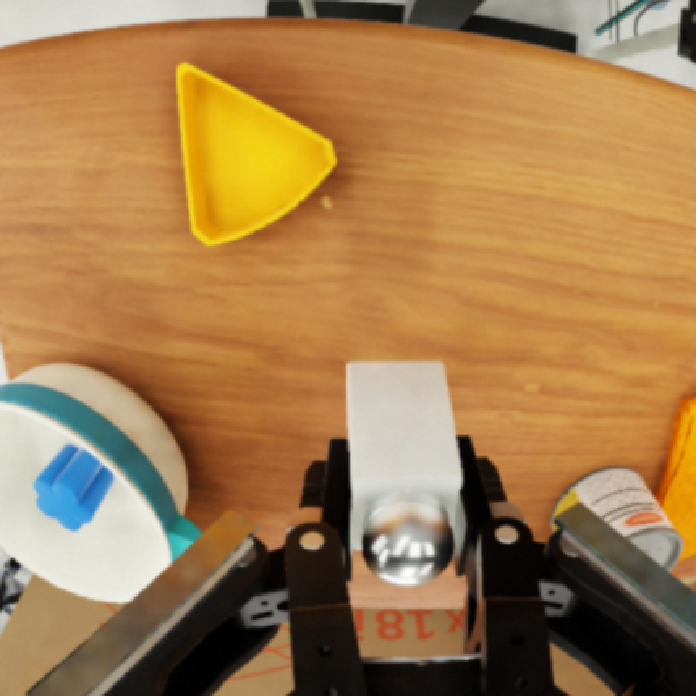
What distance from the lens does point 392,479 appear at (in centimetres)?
12.0

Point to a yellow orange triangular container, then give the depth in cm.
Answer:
(235, 177), 18.3 cm

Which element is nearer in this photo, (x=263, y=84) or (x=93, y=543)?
(x=263, y=84)

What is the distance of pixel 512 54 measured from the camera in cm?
16.1

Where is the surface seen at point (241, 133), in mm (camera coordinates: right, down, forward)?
(-43, -85, 176)

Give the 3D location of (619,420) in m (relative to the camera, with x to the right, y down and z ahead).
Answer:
(0.148, 0.042, 0.234)

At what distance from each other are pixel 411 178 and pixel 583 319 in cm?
10.6

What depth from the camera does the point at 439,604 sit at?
303 millimetres

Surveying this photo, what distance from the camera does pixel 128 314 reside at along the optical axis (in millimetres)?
216

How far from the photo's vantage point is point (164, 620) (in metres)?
0.079

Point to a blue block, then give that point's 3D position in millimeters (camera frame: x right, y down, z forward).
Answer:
(80,475), at (-145, 71, 227)

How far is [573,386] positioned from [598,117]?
13.1 centimetres

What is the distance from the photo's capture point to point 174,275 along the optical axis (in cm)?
20.7

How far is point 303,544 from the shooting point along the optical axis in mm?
101

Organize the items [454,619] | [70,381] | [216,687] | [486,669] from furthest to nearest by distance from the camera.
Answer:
1. [454,619]
2. [70,381]
3. [216,687]
4. [486,669]

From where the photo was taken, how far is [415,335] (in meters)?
0.215

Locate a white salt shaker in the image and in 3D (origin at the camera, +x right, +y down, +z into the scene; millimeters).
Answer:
(407, 507), at (14, 39, 113)

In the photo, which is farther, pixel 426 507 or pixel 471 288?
pixel 471 288

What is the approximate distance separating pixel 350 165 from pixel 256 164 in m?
0.038

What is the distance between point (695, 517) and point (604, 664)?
0.250 meters
